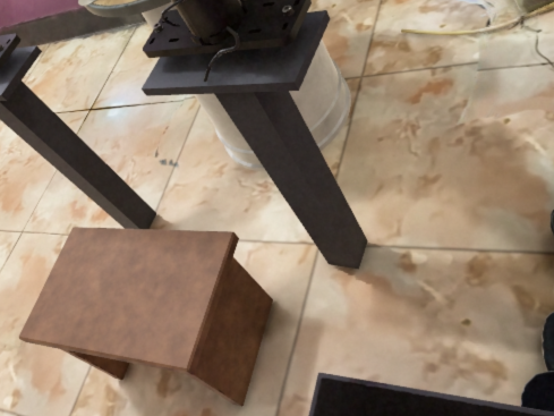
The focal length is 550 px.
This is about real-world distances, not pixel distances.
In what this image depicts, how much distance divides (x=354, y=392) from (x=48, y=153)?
2.234 feet

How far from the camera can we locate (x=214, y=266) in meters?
0.778

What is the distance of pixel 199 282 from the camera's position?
30.40 inches

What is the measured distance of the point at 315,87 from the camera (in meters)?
1.054

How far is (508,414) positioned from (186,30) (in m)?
0.573

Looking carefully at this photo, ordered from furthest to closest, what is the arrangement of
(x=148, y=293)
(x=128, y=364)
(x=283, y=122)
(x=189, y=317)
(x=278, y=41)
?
1. (x=128, y=364)
2. (x=148, y=293)
3. (x=189, y=317)
4. (x=283, y=122)
5. (x=278, y=41)

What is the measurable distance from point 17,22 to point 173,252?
1507mm

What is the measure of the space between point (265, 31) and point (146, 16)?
440 mm

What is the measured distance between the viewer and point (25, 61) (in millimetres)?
830

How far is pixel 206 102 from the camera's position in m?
1.050

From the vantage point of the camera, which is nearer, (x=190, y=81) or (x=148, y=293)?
(x=190, y=81)

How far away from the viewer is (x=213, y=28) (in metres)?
0.574

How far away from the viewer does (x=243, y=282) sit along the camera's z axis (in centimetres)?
88.0

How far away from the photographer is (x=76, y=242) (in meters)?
0.928

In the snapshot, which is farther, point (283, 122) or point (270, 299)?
point (270, 299)

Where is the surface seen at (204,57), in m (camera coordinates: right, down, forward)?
(-0.085, -0.174, 0.636)

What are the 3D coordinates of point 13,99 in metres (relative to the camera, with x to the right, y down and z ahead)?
(-0.442, -0.182, 0.898)
